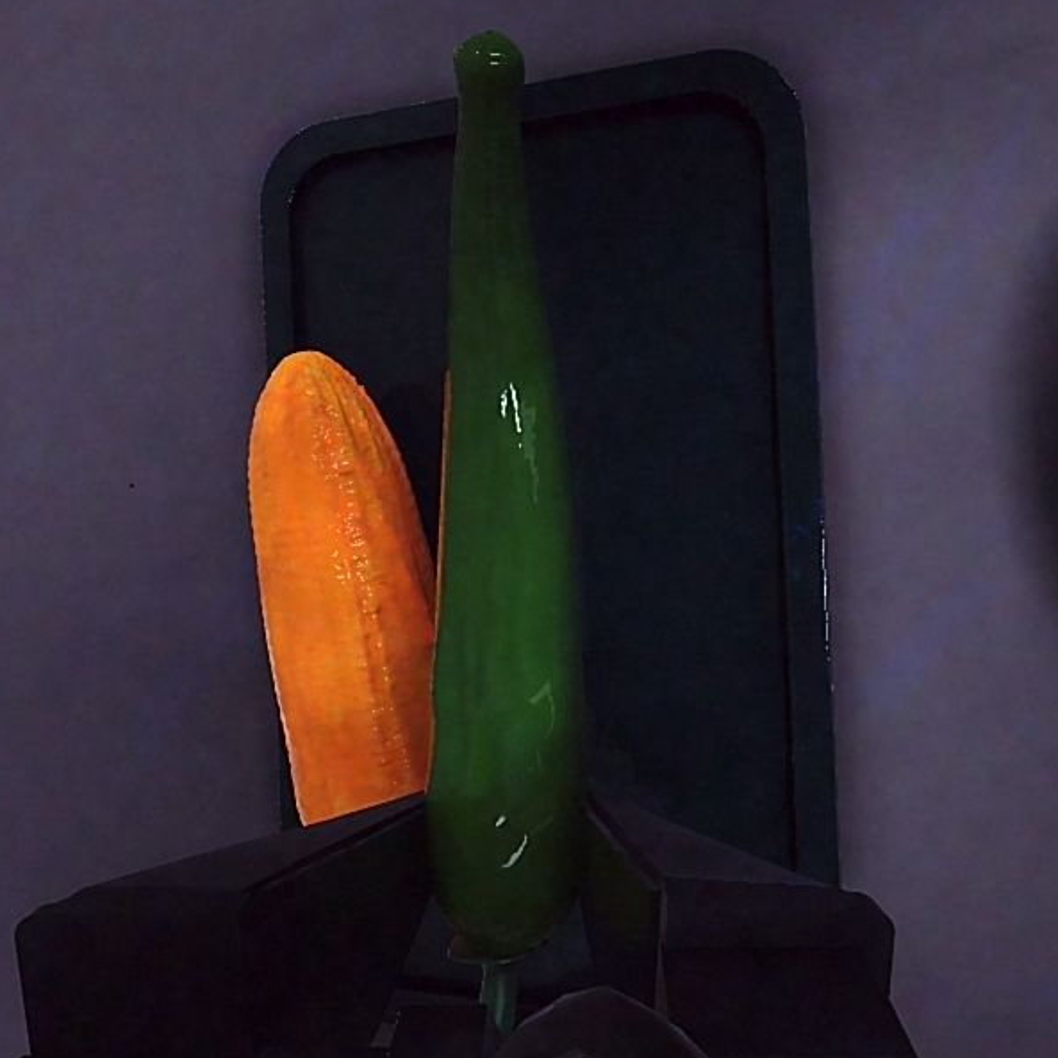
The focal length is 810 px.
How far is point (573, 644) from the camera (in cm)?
15.9
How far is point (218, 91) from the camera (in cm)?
26.4
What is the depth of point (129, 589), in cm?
27.1
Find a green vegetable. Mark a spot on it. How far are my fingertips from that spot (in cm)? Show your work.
Where the fingertips would meet: pixel (512, 797), depth ≈ 17.1 cm
Green vegetable: pixel (502, 757), depth ≈ 14.5 cm
Ahead = object depth − fingertip depth = 14.5 − 17.1 = -2.6 cm
Right of the fingertips ≈ 0.0 cm
Down from the fingertips ≈ -1.7 cm
Total distance = √(ahead² + right² + down²) = √((-2.6)² + 0.0² + (-1.7)²) = 3.1 cm
